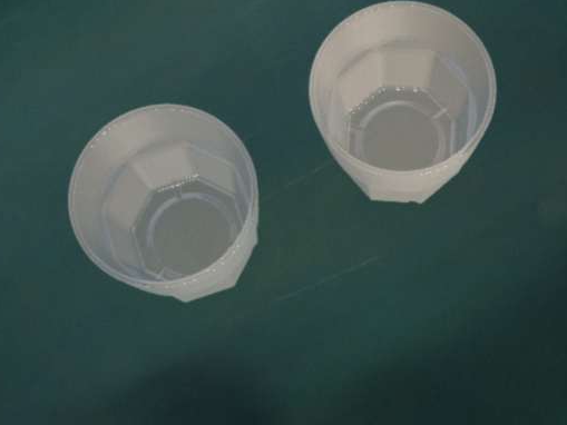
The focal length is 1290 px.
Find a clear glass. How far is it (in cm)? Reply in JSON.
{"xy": [433, 99], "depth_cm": 65.8}
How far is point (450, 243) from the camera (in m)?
0.647
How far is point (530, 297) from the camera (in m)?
0.638
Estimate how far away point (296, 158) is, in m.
0.661
